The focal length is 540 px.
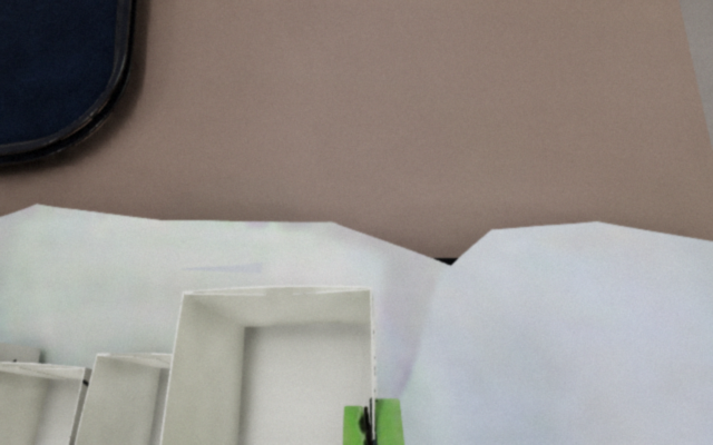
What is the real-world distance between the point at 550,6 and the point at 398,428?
0.283m

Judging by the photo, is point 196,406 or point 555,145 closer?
point 196,406

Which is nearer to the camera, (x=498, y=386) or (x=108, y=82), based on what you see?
(x=498, y=386)

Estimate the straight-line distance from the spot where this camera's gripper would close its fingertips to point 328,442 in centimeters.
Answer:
3.8

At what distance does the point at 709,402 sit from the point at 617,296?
4.9cm

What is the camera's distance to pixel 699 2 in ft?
4.433

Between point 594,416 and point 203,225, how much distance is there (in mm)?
183

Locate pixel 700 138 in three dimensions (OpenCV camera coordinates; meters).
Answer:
(0.181, -0.044, 0.283)

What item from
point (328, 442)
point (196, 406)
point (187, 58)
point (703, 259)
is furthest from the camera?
point (187, 58)

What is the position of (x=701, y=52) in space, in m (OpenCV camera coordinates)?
(0.833, -0.410, 1.301)

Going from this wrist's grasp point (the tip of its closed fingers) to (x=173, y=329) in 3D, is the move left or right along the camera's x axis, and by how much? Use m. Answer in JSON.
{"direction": "left", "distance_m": 0.093}

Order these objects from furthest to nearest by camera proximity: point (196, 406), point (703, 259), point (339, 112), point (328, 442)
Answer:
1. point (339, 112)
2. point (703, 259)
3. point (328, 442)
4. point (196, 406)

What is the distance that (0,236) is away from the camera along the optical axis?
25.3cm

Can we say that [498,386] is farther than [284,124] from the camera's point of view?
No

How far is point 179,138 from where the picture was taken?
317 mm

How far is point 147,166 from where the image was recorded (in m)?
0.312

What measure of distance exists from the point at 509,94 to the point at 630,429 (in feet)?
0.599

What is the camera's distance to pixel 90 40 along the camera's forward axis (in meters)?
0.335

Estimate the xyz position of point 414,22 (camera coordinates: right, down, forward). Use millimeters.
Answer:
(36, -122, 329)

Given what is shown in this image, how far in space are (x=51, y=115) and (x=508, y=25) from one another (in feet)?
0.906

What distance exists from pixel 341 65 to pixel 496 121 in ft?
0.321

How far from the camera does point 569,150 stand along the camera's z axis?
0.288m

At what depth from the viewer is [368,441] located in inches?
5.08

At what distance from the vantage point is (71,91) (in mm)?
323

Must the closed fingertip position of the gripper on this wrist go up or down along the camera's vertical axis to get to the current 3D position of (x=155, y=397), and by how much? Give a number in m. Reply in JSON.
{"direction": "down", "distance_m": 0.024}

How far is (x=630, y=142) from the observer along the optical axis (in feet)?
0.939

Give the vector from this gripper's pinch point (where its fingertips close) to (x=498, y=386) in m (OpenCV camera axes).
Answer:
(0.055, 0.010, 0.076)
